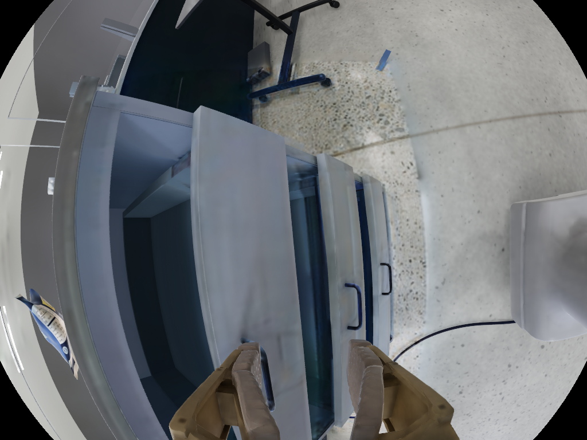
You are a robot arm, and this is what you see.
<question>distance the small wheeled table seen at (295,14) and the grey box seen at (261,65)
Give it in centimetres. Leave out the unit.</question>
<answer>40.5</answer>
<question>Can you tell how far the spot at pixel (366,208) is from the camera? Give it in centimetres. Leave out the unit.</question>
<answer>60.4</answer>
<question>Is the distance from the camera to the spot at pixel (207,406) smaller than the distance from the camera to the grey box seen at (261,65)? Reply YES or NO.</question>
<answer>YES.</answer>
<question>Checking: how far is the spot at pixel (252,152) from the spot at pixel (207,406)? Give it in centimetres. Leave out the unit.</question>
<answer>25.2</answer>
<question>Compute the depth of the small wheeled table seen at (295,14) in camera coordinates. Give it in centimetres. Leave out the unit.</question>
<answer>94.4</answer>
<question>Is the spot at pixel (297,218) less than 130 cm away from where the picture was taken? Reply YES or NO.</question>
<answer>YES.</answer>
